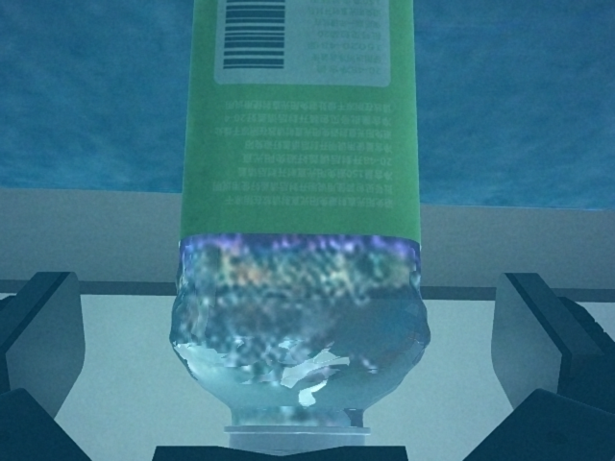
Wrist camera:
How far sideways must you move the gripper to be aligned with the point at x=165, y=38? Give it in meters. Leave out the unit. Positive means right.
-0.048
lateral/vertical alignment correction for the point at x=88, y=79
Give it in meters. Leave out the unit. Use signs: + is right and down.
[-0.087, -0.027]
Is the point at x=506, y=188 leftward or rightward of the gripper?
right
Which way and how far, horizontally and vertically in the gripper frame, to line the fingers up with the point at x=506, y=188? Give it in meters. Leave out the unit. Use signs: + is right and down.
[0.125, 0.049]
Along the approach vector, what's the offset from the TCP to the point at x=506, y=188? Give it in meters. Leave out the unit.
0.272
